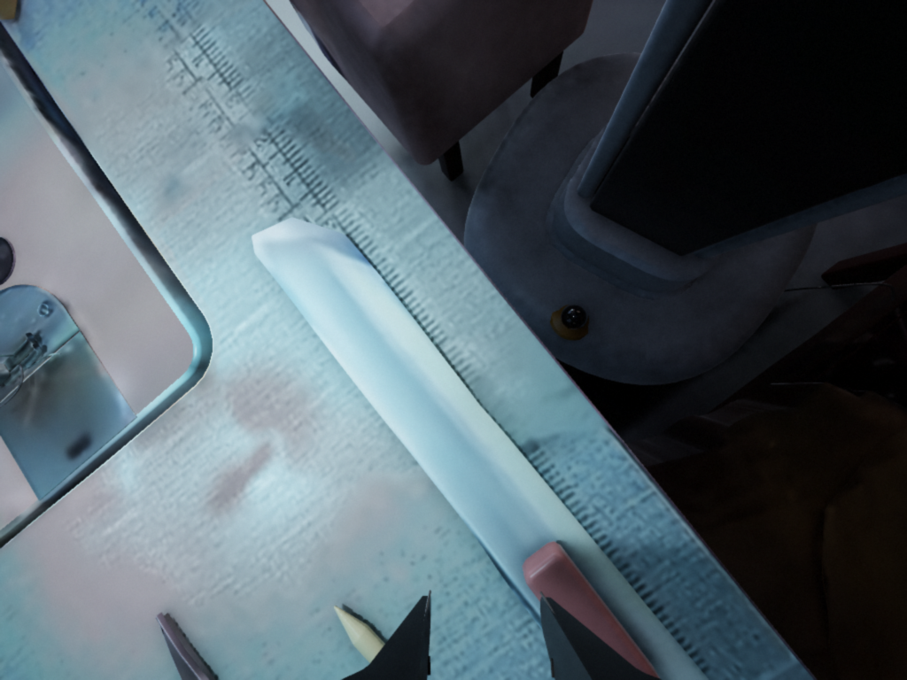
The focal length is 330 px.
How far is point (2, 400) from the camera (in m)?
0.16
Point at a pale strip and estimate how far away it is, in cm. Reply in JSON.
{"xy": [375, 350], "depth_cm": 13.4}
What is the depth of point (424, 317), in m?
0.14
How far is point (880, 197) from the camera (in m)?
0.24
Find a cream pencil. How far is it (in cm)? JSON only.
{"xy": [367, 642], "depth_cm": 13.0}
